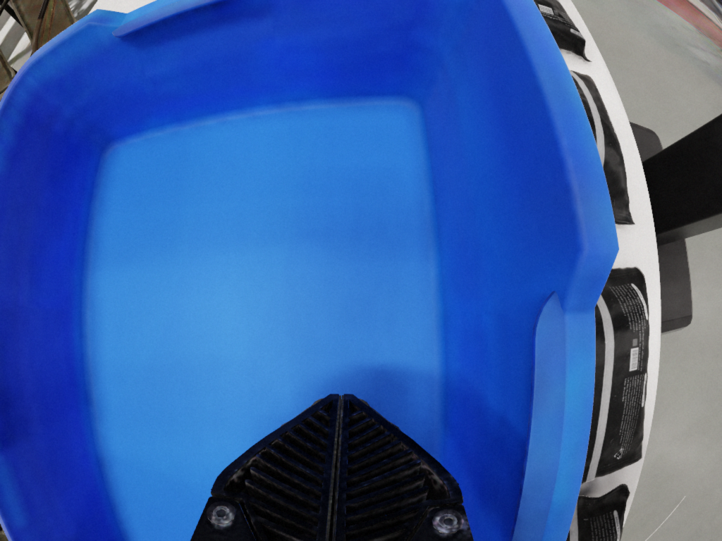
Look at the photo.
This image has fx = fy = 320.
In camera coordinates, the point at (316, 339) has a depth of 12.8 cm.
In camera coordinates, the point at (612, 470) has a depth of 13.1 cm.
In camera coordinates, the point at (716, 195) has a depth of 27.3 cm.
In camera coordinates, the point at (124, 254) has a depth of 13.7 cm.
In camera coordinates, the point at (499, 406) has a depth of 8.1 cm.
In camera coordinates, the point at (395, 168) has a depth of 13.5 cm.
